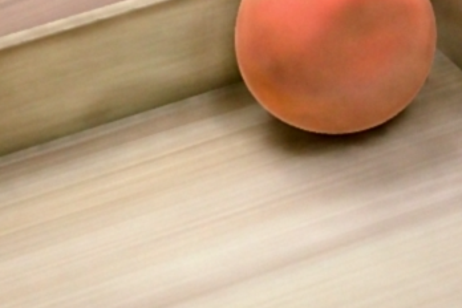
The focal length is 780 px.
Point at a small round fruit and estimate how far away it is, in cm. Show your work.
Pixel: (309, 1)
Edge pixels: (235, 37), (436, 37)
Span in the image = 436 - 235 = 201 px
Real span ≈ 5.0 cm
Depth = focal length * real span / span in the image = 780 * 5.0 / 201 = 19.4 cm
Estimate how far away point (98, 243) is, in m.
0.186
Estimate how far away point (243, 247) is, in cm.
17.4
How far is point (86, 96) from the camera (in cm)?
22.6
